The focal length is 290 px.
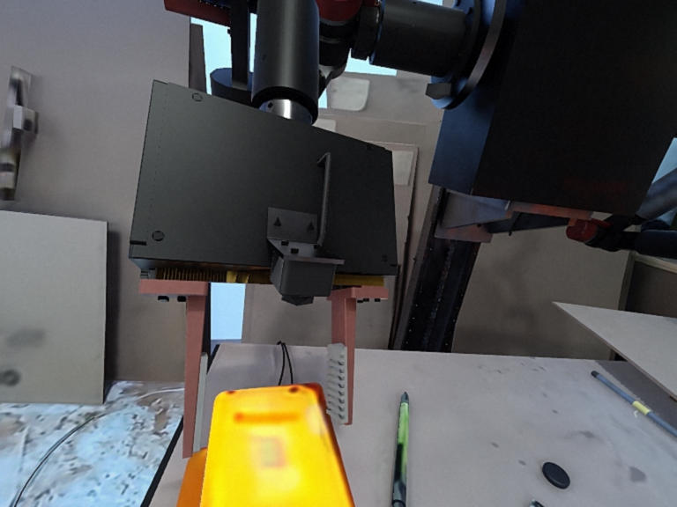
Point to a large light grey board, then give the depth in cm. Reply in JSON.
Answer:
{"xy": [650, 357], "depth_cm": 45.6}

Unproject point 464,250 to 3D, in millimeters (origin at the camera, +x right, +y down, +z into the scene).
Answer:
(334, -8, 767)

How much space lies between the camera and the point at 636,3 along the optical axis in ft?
1.18

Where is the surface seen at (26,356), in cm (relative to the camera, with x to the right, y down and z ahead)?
(-118.8, 39.1, 109.8)

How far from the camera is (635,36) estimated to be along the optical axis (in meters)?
0.37

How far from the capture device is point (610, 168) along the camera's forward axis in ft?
1.42

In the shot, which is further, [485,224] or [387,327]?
[387,327]

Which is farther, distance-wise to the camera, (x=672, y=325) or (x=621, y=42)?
(x=672, y=325)

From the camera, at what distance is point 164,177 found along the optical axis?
0.13 metres

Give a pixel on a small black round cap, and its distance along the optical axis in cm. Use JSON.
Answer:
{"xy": [553, 476], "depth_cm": 29.2}

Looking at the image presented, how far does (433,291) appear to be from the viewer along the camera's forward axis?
2.637 feet

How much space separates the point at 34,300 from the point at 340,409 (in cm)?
146.9

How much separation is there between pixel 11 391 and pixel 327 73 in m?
1.61

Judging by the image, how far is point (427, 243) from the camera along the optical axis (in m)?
0.72

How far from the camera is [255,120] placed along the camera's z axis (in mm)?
156

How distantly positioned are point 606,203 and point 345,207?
1.662ft

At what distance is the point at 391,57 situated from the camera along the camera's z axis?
0.40 m

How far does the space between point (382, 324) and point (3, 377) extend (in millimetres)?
1465
